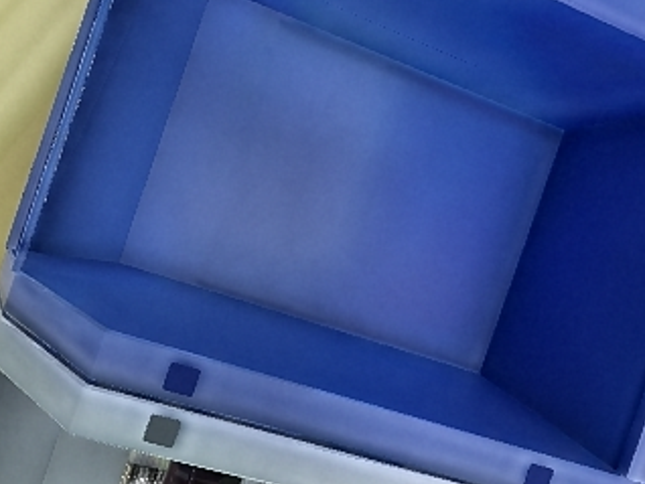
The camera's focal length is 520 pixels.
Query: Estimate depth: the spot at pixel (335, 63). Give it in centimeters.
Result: 18.4 centimeters.
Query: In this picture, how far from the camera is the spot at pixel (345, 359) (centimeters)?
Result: 15.3 centimeters.
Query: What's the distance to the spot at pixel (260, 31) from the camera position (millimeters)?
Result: 179 millimeters.
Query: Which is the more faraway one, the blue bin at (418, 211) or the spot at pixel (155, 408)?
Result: The blue bin at (418, 211).
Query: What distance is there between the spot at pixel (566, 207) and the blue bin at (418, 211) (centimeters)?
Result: 5.2 centimeters.
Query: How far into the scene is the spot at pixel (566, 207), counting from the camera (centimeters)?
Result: 18.6 centimeters.
